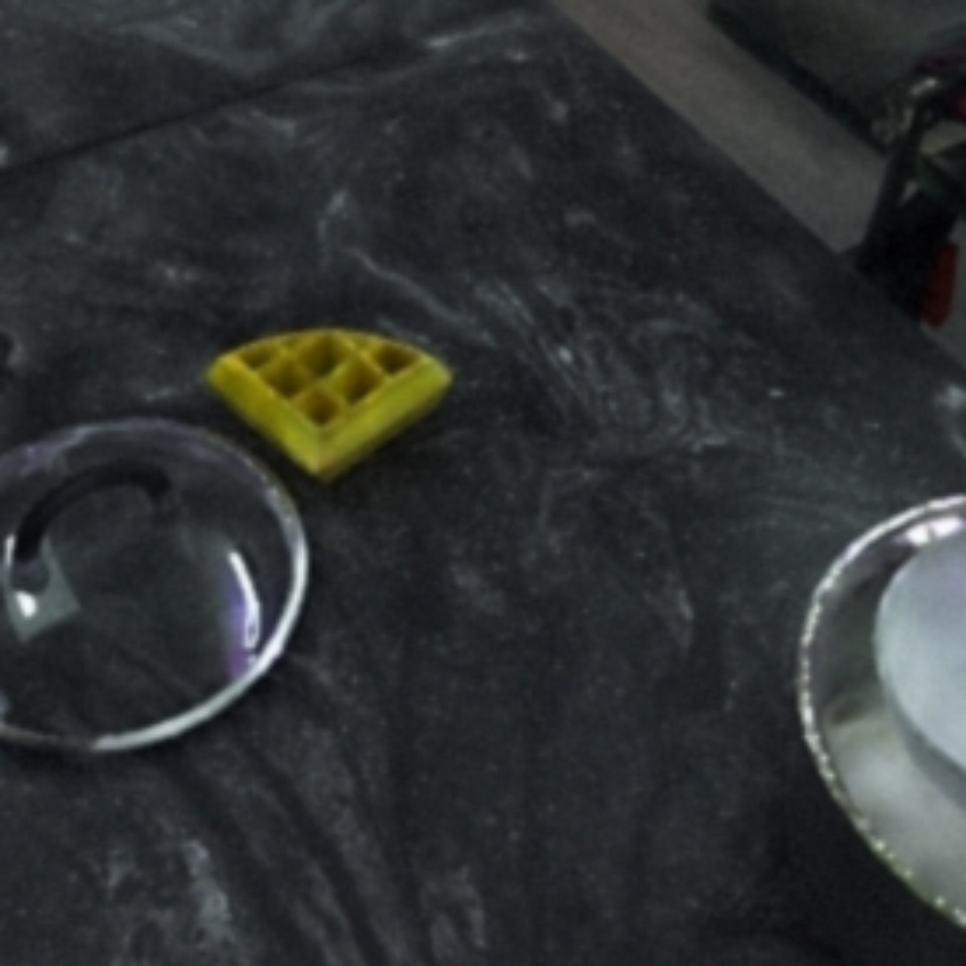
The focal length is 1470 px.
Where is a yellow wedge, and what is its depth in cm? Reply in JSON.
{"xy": [316, 386], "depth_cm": 66.1}
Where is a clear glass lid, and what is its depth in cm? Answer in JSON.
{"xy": [61, 593], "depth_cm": 59.5}
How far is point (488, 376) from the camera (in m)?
0.71
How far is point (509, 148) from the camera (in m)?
0.83
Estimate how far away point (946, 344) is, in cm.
217.0
